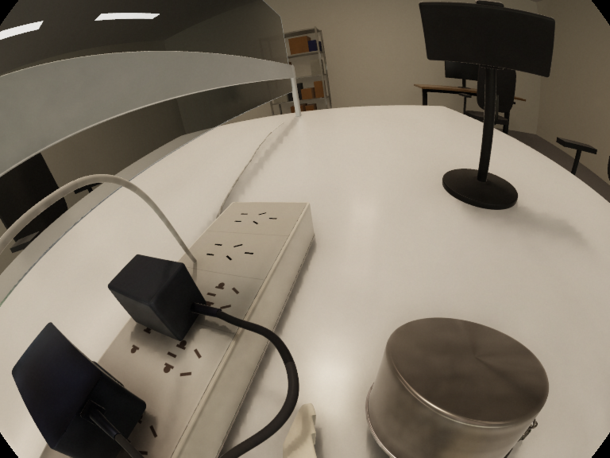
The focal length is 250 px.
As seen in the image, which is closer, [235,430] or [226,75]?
[235,430]

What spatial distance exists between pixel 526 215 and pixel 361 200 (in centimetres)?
20.8

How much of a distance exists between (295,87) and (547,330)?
97.1 cm

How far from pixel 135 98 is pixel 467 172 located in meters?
0.390

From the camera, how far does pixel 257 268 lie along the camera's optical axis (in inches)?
6.24

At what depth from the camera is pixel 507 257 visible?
174 mm

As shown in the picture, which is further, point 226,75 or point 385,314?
point 226,75

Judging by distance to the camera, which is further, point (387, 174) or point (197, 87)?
point (387, 174)

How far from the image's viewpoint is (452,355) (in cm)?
7.9

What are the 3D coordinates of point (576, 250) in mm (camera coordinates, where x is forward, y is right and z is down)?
(153, 283, 23)

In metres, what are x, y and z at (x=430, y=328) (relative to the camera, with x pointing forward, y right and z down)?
(0.102, 0.059, 0.047)

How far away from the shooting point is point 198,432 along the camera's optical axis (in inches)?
3.15

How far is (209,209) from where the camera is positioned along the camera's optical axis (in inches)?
13.04

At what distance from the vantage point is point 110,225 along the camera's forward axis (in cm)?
35.4

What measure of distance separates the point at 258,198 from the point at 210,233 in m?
0.141

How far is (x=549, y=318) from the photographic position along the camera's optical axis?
0.115 m

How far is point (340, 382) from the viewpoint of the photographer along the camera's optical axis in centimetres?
12.4
